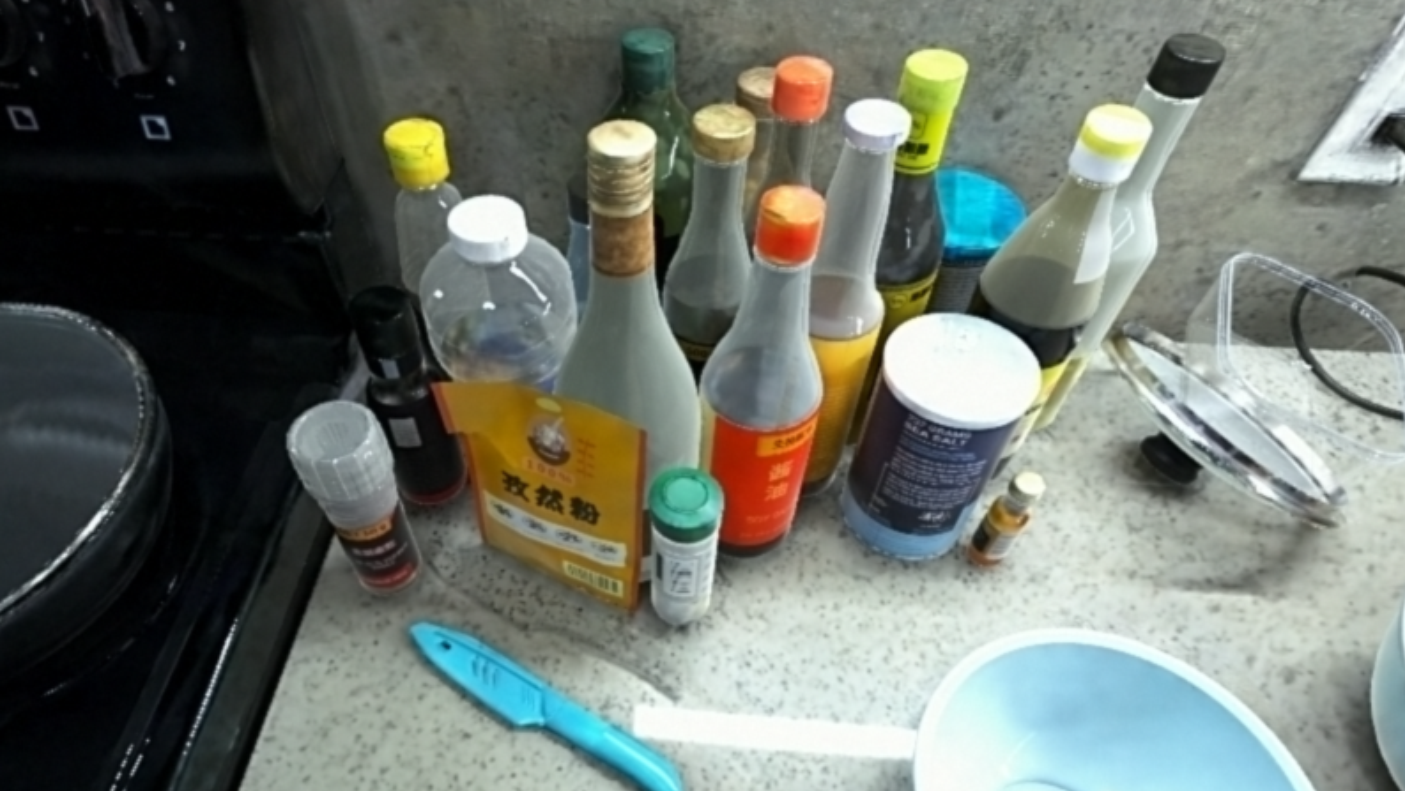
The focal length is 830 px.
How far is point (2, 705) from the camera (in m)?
0.441
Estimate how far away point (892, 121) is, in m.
0.389
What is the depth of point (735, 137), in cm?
40.6
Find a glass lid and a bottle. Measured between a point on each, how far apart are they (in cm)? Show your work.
Glass lid: at (11, 469), depth ≈ 42.0 cm
Bottle: at (1057, 238), depth ≈ 44.4 cm
Offset across the image ≈ 55.6 cm
Depth offset = 44.4 - 42.0 = 2.4 cm
Total distance = √(offset across the image² + depth offset²) = √(55.6² + 2.4²) = 55.7 cm
